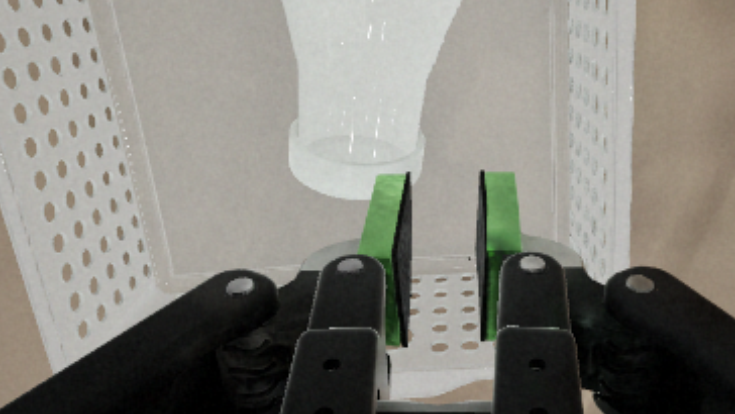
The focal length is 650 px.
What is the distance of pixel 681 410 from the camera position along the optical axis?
0.367ft

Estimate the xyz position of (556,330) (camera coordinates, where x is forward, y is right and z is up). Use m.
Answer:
(0.096, 0.028, -0.018)

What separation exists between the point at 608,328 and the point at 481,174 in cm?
5.6

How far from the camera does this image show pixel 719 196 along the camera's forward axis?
282 mm

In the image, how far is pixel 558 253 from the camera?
5.06 inches

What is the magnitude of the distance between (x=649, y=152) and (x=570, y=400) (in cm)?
22.6

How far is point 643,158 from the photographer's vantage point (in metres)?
0.281

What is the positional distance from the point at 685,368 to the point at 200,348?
81 mm

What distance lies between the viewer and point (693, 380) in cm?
10.7

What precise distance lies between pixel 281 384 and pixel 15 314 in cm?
27.5

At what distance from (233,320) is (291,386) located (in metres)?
0.025

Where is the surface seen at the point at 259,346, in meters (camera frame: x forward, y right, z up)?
(0.118, -0.018, -0.024)

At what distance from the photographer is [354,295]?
0.374 feet

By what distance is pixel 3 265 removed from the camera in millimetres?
341

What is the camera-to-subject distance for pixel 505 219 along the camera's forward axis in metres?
0.135

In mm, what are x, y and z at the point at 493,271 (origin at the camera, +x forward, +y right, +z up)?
(127, 25, -13)

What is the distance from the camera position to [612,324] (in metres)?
0.108
